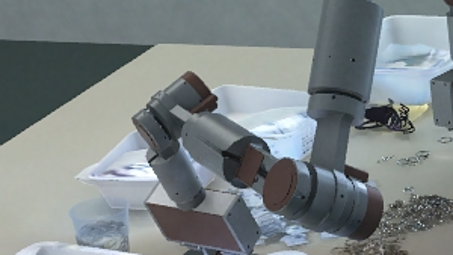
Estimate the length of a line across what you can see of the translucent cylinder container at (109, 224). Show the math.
Actual span ≈ 9.1 cm
Edge pixels: (72, 224), (129, 224)
Span in pixels = 129 - 72 = 57 px
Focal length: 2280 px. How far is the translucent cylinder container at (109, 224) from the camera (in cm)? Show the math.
Depth = focal length * actual span / span in pixels = 2280 * 9.1 / 57 = 364.0 cm
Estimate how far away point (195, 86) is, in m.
3.12
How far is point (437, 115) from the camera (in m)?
3.90
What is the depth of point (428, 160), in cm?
405.5
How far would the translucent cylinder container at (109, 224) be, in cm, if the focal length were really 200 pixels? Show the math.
Depth = focal length * actual span / span in pixels = 200 * 9.1 / 57 = 31.9 cm
